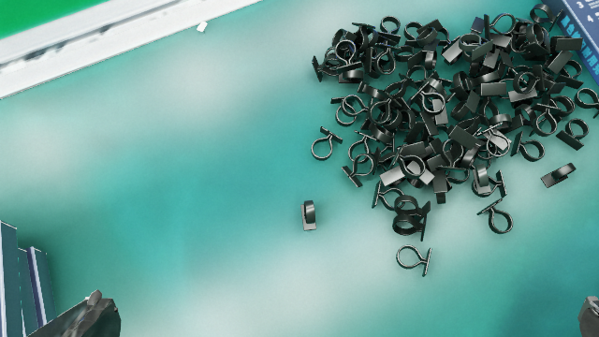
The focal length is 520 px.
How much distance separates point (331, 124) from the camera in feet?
1.00

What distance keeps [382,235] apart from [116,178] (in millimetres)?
152

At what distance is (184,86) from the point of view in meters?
0.31

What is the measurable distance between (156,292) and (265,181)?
83mm

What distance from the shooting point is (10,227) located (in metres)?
0.23

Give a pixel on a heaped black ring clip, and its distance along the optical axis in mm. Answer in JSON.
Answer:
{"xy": [554, 65], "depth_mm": 309}

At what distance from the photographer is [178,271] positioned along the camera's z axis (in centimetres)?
27.3

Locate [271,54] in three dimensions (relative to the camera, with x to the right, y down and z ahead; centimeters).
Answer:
(-1.7, -7.1, 32.1)

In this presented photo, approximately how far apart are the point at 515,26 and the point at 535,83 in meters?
0.04

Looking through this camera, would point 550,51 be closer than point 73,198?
No

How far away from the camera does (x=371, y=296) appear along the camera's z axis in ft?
0.89

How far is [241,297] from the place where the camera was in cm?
26.9

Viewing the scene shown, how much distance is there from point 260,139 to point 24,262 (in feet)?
0.45

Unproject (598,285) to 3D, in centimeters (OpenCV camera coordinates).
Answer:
(16.2, 6.3, 27.8)

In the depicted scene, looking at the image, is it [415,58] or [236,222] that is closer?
[236,222]

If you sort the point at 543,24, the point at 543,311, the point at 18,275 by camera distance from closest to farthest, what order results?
the point at 18,275 < the point at 543,311 < the point at 543,24

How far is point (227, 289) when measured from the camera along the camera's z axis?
270mm

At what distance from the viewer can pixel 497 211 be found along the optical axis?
285mm
